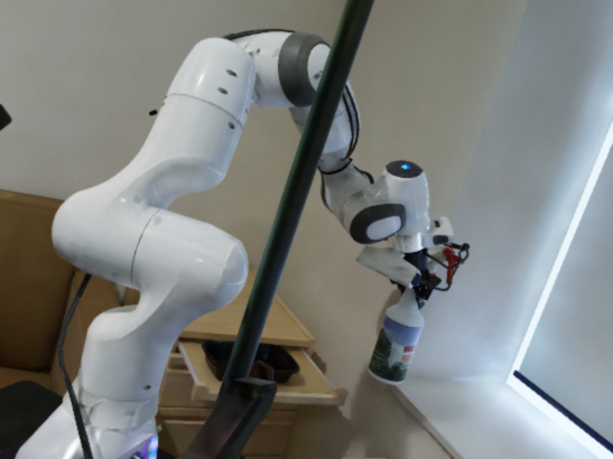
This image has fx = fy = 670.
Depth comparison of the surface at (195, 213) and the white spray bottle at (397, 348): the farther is the surface at (195, 213).
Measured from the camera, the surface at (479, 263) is 5.2 ft away.
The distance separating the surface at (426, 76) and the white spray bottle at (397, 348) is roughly 2.3 ft.
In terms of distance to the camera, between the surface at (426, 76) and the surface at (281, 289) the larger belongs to the surface at (281, 289).
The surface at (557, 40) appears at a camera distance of 4.8 ft.
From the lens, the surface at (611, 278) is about 5.1 ft away.
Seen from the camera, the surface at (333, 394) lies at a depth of 5.3 ft.
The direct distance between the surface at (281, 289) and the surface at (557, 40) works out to 3.8 ft.
